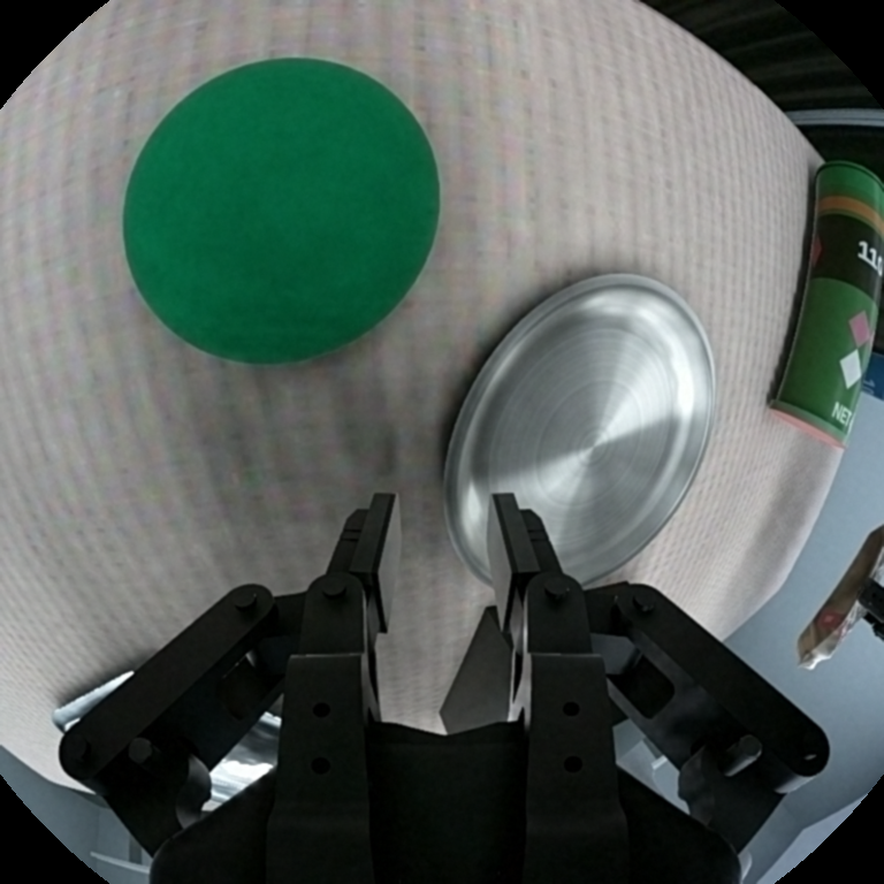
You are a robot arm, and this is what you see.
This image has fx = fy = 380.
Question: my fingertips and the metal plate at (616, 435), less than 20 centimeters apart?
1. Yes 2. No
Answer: 1. Yes

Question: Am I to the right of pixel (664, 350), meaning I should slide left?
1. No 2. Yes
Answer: 1. No

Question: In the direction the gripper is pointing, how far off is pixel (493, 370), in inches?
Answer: 0.7 inches

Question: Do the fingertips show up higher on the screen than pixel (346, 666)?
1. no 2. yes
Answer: 2. yes

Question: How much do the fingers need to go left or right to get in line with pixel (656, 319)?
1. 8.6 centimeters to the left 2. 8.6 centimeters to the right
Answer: 2. 8.6 centimeters to the right

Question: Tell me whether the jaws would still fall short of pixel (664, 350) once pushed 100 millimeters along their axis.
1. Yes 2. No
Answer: 2. No

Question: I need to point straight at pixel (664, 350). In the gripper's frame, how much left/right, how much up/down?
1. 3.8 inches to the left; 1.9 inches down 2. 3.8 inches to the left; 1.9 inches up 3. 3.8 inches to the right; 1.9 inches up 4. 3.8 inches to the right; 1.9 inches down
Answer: 3. 3.8 inches to the right; 1.9 inches up

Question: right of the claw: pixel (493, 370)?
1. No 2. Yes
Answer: 2. Yes

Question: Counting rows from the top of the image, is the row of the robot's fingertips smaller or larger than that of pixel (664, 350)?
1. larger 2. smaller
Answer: 1. larger

